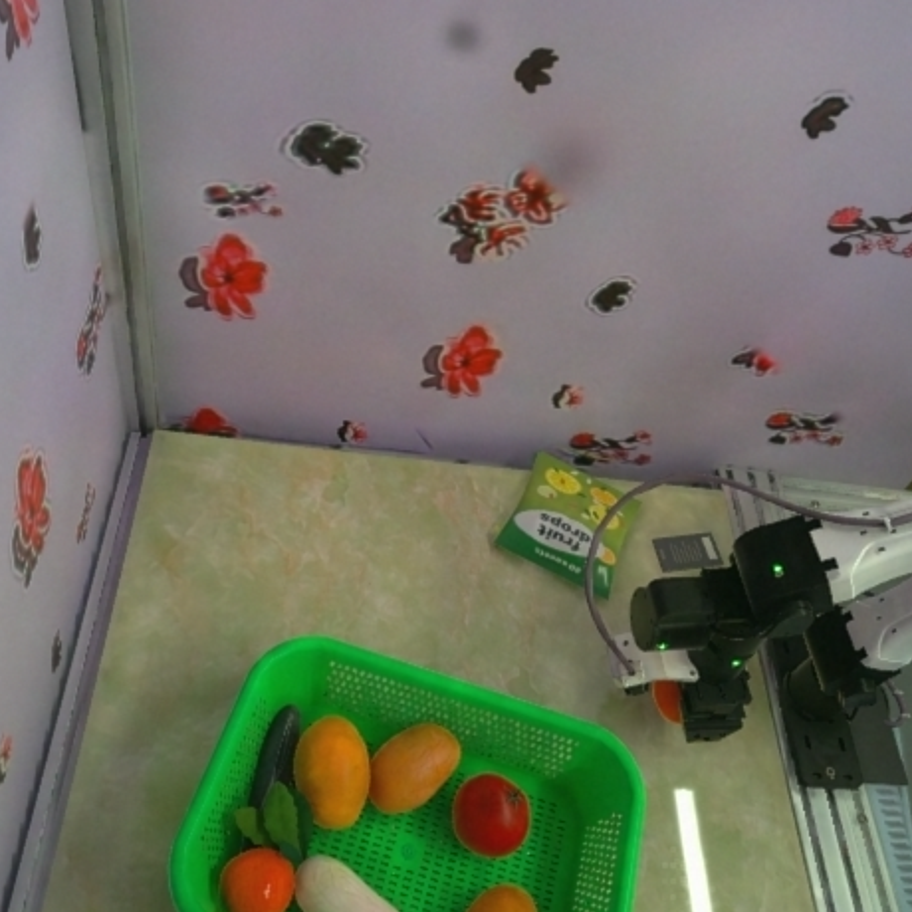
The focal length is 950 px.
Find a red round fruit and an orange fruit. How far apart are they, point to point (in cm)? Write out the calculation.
Red round fruit: at (500, 825), depth: about 84.2 cm
Orange fruit: at (256, 879), depth: about 78.7 cm
Gap across the image: about 20.4 cm
Depth gap = 84.2 - 78.7 = 5.5 cm
Straight-line distance = sqrt(gap across the image^2 + depth gap^2) = sqrt(20.4^2 + 5.5^2) = 21.1 cm
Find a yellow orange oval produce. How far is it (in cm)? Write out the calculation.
Pixel: (342, 748)
Edge pixels: (332, 715), (332, 828)
Span in the image = 828 - 715 = 113 px
True span: about 9.6 cm
Depth = focal length * true span / span in the image = 950 * 9.6 / 113 = 80.7 cm
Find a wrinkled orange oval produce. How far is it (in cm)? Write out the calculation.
Pixel: (437, 758)
Edge pixels: (373, 804), (447, 730)
Span in the image = sqrt((447 - 373)^2 + (804 - 730)^2) = 105 px
True span: about 9.3 cm
Depth = focal length * true span / span in the image = 950 * 9.3 / 105 = 84.1 cm
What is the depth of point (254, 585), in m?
1.013
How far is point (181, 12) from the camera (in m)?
0.761
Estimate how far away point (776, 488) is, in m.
1.266
